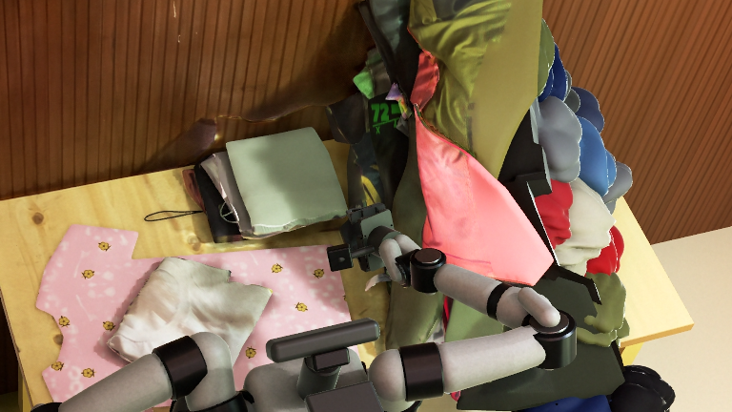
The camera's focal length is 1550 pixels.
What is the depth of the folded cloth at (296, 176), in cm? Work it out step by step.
True size ~ 20.4 cm
Edge pixels: (239, 191), (333, 168)
Apparent size = sqrt((333 - 239)**2 + (191 - 168)**2) = 97 px
Depth = focal length * true size / apparent size = 1550 * 20.4 / 97 = 326.0 cm
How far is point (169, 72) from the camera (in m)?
2.960
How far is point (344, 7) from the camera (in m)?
3.000
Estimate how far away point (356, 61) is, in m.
3.147
